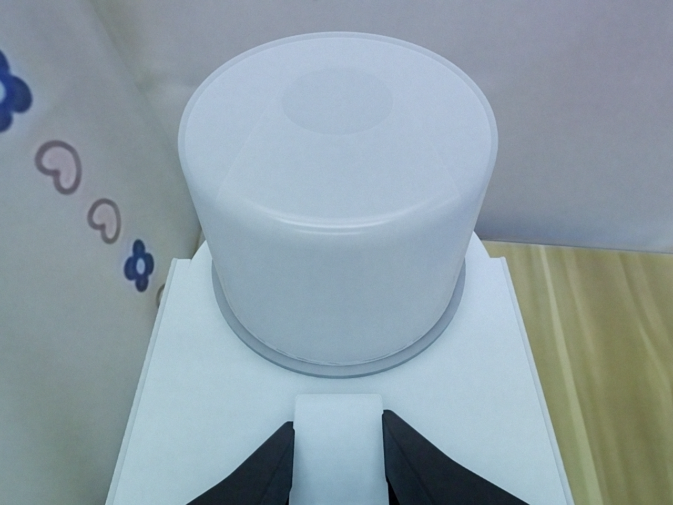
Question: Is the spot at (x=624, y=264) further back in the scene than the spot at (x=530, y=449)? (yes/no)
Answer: yes

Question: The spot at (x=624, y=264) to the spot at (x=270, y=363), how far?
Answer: about 35.4 cm

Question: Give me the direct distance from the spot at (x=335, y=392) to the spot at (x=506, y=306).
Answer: about 6.0 cm

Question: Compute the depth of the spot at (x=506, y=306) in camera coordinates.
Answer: about 13.0 cm

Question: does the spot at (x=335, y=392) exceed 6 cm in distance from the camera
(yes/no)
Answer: yes

